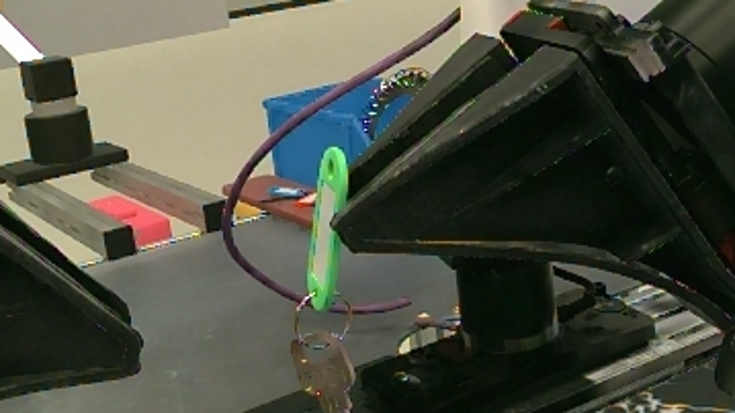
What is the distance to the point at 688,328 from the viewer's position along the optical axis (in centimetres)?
76.7

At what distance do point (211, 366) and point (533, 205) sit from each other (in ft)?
1.62

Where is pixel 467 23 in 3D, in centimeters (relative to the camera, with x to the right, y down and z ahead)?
(5.7, -10.4, 61.1)

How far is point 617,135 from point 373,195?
0.07m

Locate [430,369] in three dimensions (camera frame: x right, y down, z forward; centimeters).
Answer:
(4.0, 10.4, 68.5)

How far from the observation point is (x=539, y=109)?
30.3 cm

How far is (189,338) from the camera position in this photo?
32.29 inches

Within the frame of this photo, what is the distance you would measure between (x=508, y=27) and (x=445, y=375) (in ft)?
1.25

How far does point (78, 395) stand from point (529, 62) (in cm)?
53.4

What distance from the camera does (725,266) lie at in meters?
0.32

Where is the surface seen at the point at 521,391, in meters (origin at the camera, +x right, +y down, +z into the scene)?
(0.095, 0.116, 0.678)

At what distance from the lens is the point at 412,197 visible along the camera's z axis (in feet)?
0.99

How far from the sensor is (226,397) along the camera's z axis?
0.71 meters

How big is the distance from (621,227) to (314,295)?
92 mm

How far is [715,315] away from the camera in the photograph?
314 millimetres

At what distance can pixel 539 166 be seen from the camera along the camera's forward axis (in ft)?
0.97

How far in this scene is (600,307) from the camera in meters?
0.75
